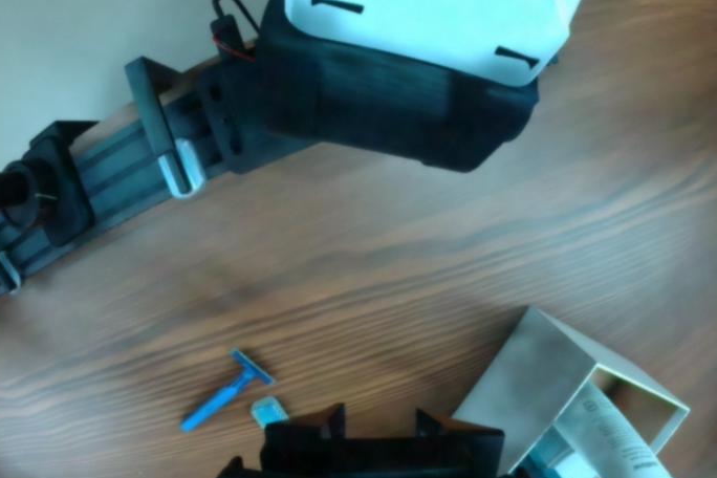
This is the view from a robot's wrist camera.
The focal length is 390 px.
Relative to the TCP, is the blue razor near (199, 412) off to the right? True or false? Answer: false
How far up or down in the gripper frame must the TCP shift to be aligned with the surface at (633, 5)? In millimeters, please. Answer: 319 mm up
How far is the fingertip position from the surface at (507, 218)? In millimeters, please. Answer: 187 mm
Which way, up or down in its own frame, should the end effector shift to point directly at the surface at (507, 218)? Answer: up
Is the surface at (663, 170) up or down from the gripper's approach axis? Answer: up
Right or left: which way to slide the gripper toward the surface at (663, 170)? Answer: right
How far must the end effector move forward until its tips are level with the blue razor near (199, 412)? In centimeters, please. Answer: 9.2 cm
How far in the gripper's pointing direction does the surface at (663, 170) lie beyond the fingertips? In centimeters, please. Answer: 13.1 cm
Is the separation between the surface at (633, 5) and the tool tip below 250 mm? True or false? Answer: false
